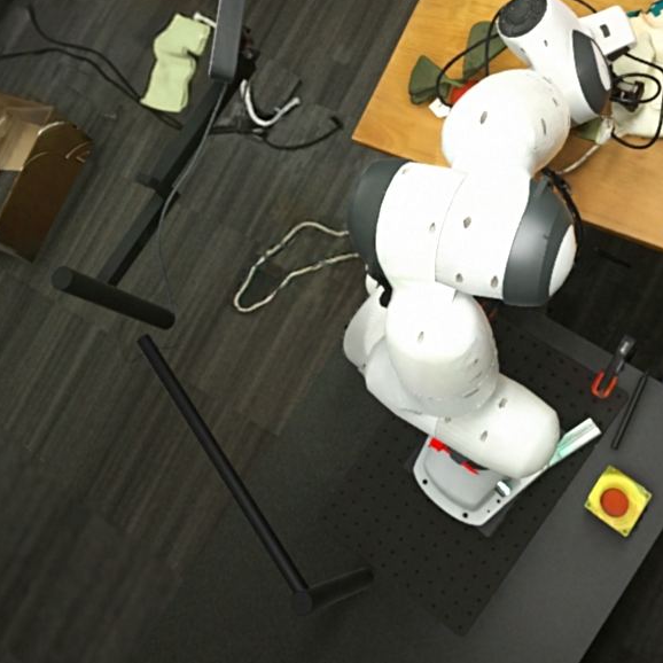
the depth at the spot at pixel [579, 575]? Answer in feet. 4.5 ft
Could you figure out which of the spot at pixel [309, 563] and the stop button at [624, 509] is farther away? the spot at pixel [309, 563]
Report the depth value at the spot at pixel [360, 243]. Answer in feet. 2.7 ft
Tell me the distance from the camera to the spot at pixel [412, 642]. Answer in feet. 4.7 ft
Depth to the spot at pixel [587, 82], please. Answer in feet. 3.4 ft
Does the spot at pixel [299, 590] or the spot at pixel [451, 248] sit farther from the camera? the spot at pixel [299, 590]
